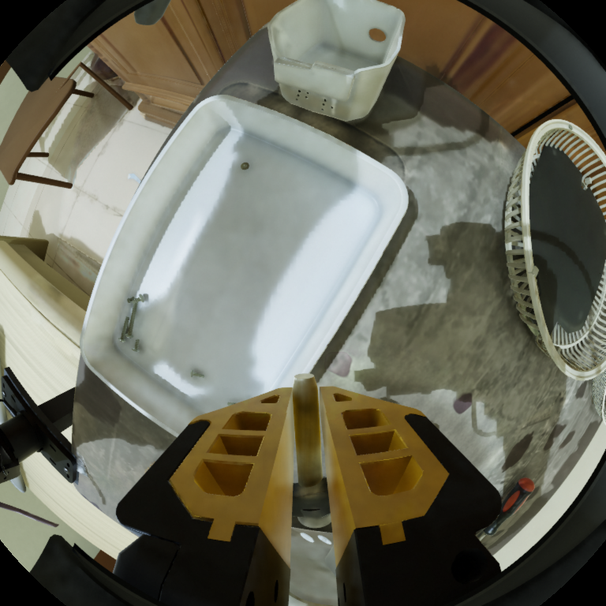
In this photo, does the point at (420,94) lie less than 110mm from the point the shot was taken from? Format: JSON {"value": false}
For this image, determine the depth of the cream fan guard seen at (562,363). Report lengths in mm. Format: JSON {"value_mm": 137}
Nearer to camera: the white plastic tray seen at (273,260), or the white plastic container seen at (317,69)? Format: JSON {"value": "white plastic container"}
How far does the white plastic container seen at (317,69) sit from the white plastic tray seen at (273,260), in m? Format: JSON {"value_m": 0.139}
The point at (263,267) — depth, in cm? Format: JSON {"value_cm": 19.4}
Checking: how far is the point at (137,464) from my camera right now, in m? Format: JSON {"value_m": 0.221}
